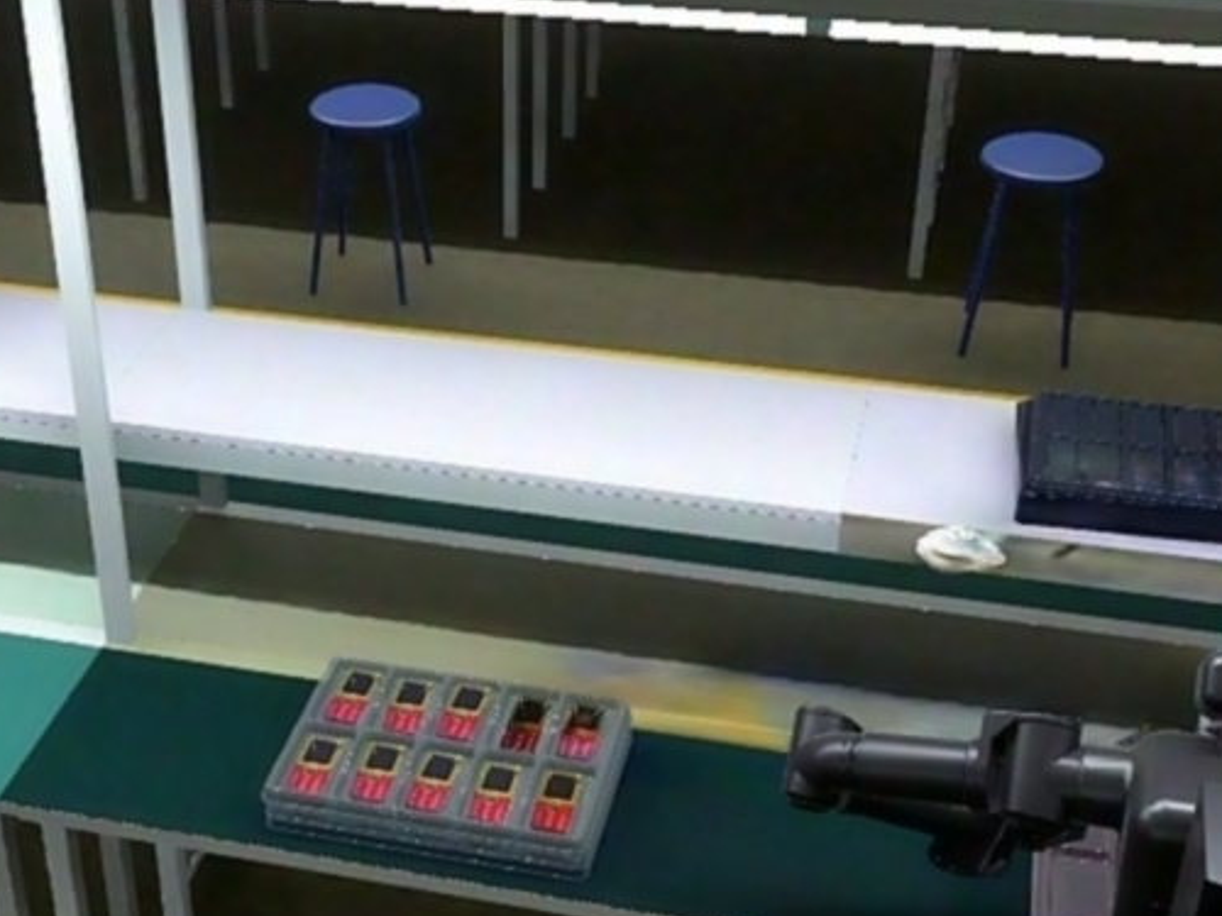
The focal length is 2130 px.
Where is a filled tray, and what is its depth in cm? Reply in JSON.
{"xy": [343, 780], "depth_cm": 318.7}
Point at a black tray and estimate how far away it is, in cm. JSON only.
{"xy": [1154, 467], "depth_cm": 306.1}
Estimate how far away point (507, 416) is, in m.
3.393
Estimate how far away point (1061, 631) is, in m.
3.582
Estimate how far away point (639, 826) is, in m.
3.195
